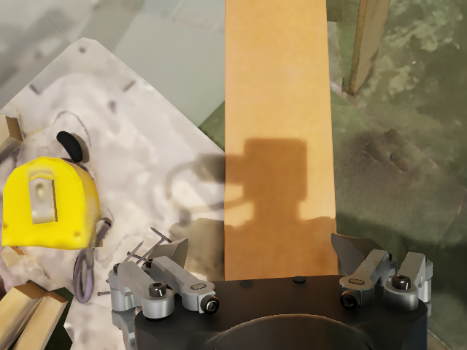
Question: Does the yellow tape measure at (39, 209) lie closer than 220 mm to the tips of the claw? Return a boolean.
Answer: True

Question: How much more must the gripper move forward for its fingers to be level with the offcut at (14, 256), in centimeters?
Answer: 4.9 cm.

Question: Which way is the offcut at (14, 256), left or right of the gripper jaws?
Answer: Left.

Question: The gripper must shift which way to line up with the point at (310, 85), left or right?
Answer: Right.

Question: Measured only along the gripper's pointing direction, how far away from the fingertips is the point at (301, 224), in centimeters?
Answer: 3.9 cm.

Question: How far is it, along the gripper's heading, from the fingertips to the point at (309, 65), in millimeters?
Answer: 77 mm.

